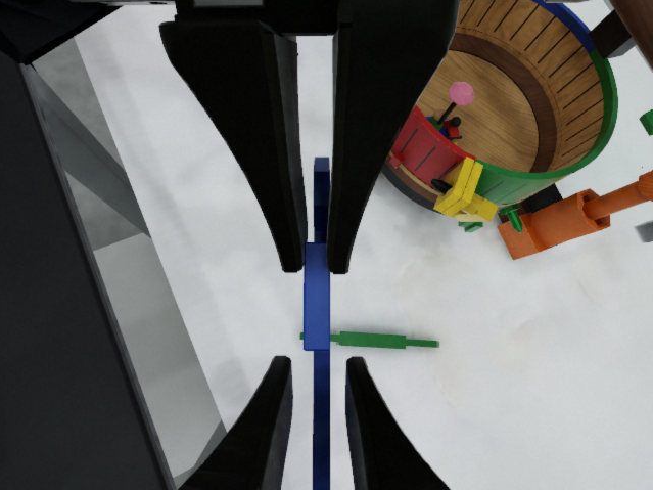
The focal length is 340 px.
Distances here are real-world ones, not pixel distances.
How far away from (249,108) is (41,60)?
1497 millimetres

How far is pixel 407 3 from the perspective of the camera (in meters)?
0.061

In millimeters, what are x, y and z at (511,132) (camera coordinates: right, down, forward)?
(187, -114, 347)

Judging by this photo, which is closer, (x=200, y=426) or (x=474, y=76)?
(x=474, y=76)

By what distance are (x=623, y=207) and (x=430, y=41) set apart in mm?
278

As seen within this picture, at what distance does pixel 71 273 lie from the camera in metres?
0.214

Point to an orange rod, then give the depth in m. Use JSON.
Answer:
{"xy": [612, 199], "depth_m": 0.259}

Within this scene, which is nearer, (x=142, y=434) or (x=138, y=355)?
(x=142, y=434)

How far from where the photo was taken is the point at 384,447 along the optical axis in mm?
86

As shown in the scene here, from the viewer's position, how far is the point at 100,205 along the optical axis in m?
1.034

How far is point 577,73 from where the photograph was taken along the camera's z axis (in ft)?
1.008

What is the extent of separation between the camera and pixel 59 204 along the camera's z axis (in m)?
0.223

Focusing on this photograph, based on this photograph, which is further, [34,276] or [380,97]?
[34,276]

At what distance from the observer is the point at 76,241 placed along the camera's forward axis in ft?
0.718

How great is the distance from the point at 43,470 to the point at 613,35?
1.600 feet

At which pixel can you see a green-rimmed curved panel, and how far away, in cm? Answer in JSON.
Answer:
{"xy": [587, 115], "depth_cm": 29.8}

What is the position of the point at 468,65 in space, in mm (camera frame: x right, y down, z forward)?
(148, -187, 358)

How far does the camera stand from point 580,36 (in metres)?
0.295
